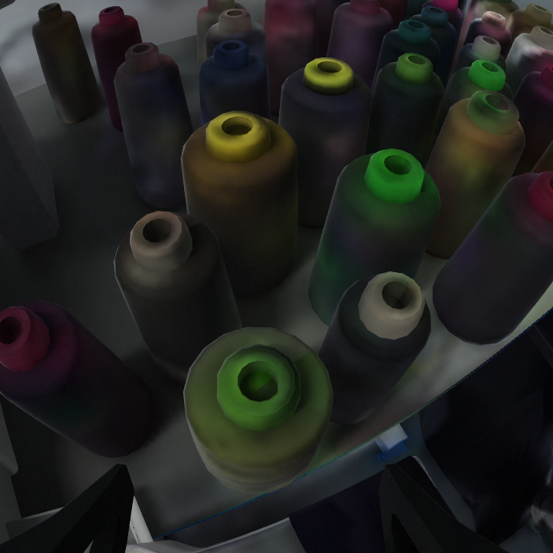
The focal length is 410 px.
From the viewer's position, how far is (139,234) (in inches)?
6.35

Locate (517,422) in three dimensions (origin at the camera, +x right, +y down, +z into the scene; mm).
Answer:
(635, 402, 931)

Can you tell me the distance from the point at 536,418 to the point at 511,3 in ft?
3.25

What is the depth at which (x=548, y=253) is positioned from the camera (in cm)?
18.4

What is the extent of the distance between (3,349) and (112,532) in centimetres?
7.7

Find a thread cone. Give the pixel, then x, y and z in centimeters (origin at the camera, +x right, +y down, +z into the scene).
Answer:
[287, 390], at (0.4, 3.6, 12.8)

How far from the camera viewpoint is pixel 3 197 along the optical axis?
25.0 centimetres

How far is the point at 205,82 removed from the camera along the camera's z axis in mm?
247

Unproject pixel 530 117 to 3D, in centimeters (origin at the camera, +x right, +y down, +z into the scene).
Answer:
(20.6, -12.2, 27.2)

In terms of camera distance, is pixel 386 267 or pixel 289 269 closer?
pixel 386 267

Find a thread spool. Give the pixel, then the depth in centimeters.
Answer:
(153, 103), 25.0 centimeters

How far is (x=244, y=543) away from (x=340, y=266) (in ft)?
0.48

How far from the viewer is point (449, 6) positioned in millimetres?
322

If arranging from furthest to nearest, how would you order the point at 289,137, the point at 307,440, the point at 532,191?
1. the point at 289,137
2. the point at 532,191
3. the point at 307,440

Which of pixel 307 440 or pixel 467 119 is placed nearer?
pixel 307 440

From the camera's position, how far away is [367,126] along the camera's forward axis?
261 millimetres

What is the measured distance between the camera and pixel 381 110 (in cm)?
26.6

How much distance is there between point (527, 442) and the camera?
0.90m

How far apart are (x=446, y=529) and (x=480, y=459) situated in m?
1.07
